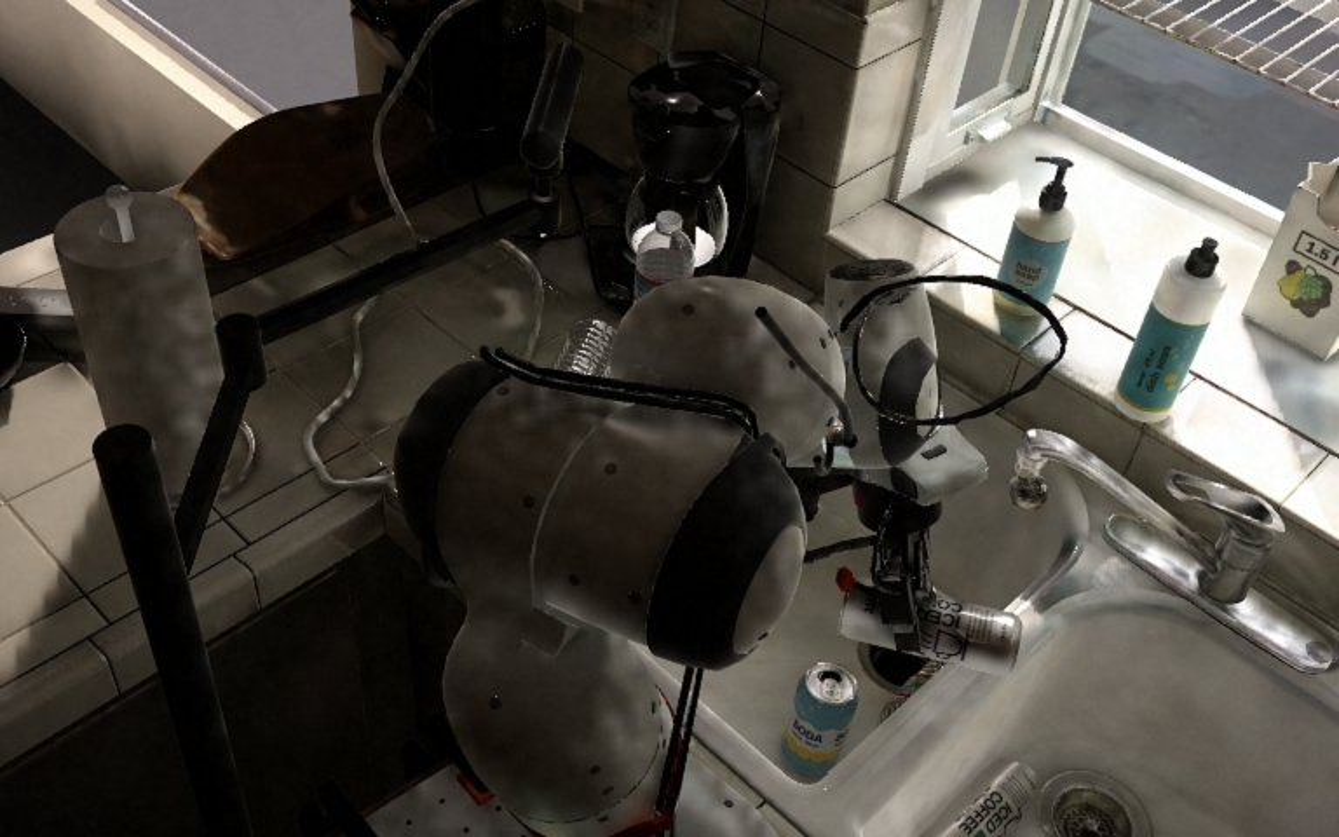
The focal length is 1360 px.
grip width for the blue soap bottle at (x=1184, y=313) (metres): 0.06
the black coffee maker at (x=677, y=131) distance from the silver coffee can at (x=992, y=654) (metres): 0.65
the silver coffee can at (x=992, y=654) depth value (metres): 1.19
